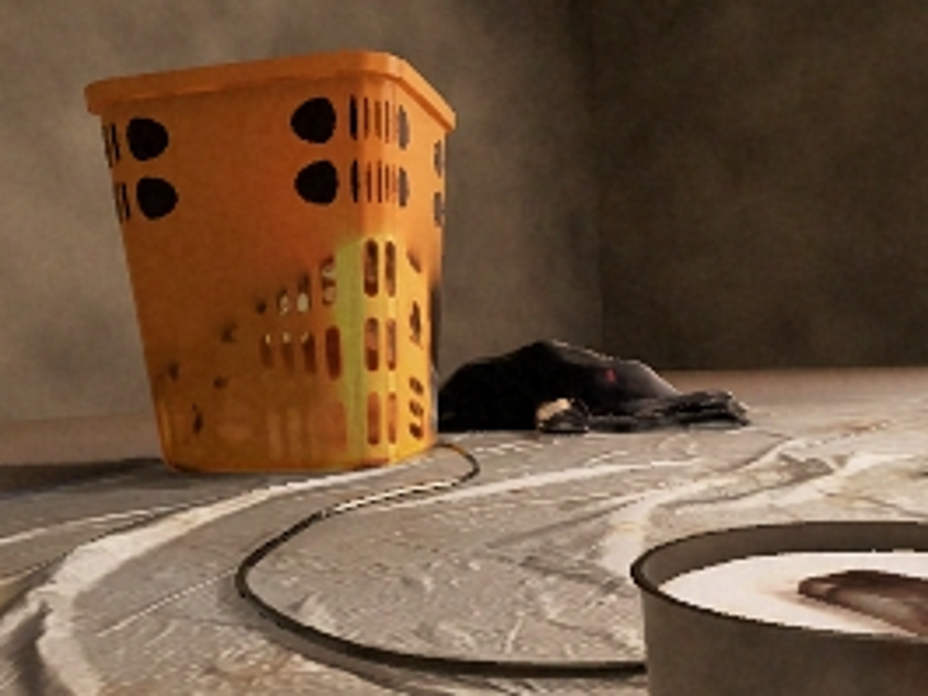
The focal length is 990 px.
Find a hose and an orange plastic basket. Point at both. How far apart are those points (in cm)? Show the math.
Hose: at (432, 662), depth ≈ 38.5 cm
Orange plastic basket: at (215, 187), depth ≈ 103.8 cm
Offset across the image ≈ 47.3 cm
Depth offset = 103.8 - 38.5 = 65.3 cm
Straight-line distance = √(offset across the image² + depth offset²) = √(47.3² + 65.3²) = 80.6 cm
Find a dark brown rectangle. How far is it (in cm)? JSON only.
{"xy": [887, 603], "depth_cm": 22.6}
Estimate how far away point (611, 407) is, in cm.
148.8
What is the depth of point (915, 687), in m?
0.192
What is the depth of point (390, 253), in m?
1.046
